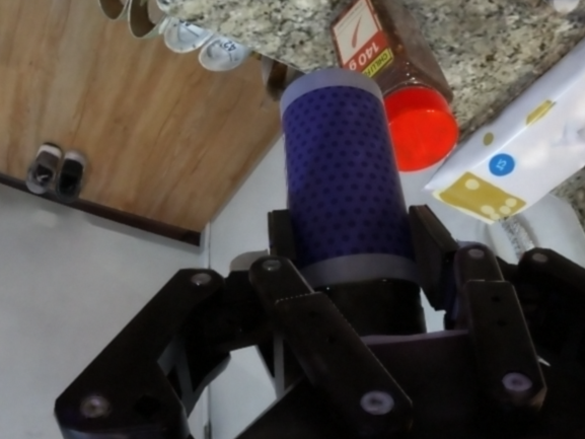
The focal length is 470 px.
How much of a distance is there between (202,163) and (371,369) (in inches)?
66.81

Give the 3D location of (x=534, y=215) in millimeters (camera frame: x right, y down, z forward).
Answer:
(382, 1, 678)

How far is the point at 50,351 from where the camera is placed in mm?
1441

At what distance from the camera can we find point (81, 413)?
2.85 inches

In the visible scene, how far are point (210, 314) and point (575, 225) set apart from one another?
2.159 ft

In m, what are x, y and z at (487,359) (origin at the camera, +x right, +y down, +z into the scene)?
(0.036, 0.027, 0.080)

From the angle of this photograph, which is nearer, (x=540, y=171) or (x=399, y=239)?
(x=399, y=239)

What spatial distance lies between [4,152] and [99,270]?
0.594 meters

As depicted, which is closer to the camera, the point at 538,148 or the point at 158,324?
the point at 158,324

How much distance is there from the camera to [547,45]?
395 mm

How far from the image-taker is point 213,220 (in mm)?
1952

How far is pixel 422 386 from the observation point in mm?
84

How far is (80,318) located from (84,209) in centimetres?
48.0

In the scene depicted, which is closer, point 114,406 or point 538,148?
point 114,406

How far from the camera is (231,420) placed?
4.466 feet

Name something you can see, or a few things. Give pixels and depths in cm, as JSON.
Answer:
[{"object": "white package", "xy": [528, 165], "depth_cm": 45.9}]

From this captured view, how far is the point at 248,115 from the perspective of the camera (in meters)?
1.550

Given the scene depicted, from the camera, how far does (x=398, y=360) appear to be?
0.302 feet
